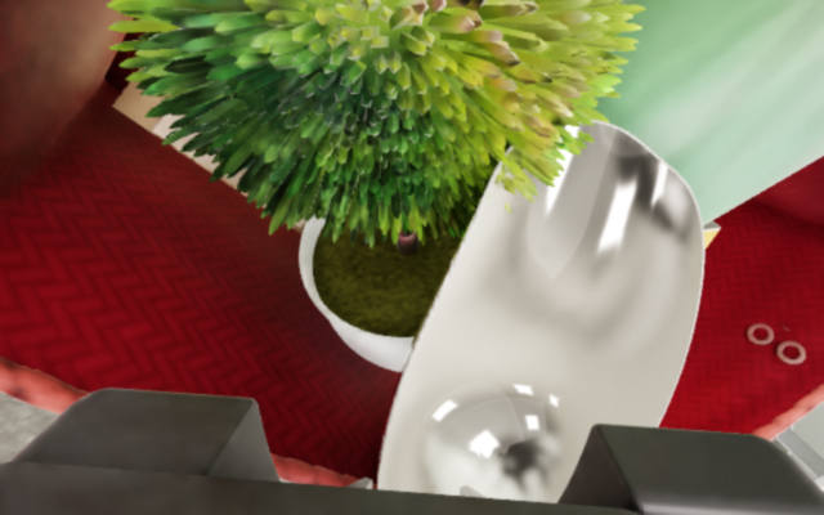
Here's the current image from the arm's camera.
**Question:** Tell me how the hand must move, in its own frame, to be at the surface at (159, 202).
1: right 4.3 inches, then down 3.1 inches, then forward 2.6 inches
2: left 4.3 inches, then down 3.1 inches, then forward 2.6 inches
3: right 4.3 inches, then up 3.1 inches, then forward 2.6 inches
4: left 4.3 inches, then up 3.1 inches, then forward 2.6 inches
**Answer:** 4

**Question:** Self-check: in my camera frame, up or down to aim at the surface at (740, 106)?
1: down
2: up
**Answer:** 2

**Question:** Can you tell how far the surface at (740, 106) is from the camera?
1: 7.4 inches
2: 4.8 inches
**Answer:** 2

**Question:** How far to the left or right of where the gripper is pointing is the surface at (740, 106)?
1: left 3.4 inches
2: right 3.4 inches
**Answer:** 2

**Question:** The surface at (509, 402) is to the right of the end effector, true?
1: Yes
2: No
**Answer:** 1

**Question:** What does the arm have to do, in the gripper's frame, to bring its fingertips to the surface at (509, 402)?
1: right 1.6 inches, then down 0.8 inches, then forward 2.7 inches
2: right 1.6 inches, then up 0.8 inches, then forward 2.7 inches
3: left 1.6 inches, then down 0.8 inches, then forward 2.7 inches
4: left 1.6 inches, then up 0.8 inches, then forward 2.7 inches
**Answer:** 1

